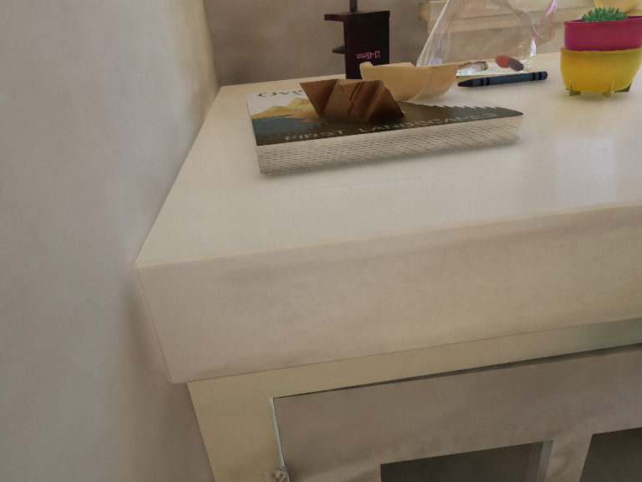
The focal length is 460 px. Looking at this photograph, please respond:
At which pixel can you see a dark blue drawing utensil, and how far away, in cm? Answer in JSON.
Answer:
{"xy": [527, 78], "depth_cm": 43.4}

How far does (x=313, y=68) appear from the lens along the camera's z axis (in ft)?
1.94

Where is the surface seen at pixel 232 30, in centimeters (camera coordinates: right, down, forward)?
(-10.8, -25.6, 56.0)

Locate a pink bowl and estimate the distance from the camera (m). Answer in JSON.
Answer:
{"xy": [600, 40], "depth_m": 0.333}

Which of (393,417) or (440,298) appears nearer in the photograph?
(440,298)

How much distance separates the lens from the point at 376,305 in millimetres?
195

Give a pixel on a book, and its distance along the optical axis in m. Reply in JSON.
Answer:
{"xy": [285, 125], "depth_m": 0.282}

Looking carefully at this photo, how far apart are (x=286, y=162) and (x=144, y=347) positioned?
121mm

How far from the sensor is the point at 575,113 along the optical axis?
0.32 m

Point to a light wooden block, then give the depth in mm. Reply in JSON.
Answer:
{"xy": [425, 83], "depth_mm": 308}

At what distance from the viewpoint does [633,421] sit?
284mm

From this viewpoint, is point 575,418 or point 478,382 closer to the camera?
point 478,382

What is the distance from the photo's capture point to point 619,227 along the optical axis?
0.19 m

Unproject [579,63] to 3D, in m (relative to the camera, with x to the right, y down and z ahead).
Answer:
(0.195, -0.134, 0.347)

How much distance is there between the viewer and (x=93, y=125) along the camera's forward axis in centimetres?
15.8

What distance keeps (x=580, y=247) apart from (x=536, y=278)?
22mm

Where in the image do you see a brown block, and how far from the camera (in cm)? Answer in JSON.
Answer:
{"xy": [363, 99], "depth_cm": 27.6}

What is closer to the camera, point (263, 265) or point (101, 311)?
point (101, 311)

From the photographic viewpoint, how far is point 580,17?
1.867 ft

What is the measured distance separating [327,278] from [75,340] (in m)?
0.09

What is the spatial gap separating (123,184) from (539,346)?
0.23 m

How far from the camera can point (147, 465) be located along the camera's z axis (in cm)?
16.9
